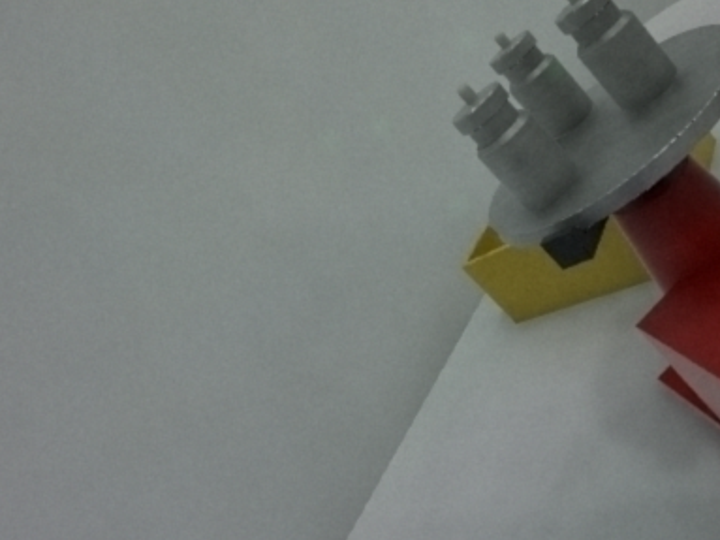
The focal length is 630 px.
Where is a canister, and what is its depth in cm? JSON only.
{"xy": [540, 85], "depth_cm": 23.4}
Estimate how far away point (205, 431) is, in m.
0.346
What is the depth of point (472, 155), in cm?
54.4
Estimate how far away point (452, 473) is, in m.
0.338
